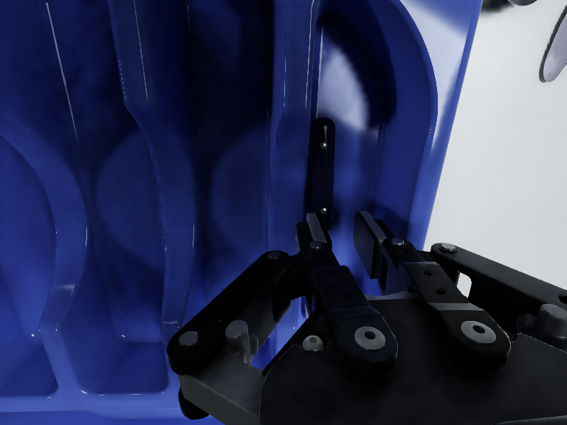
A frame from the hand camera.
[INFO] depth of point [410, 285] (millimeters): 94
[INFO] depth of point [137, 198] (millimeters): 182
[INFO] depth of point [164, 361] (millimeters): 207
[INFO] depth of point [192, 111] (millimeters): 162
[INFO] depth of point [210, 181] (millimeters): 180
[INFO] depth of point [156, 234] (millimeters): 191
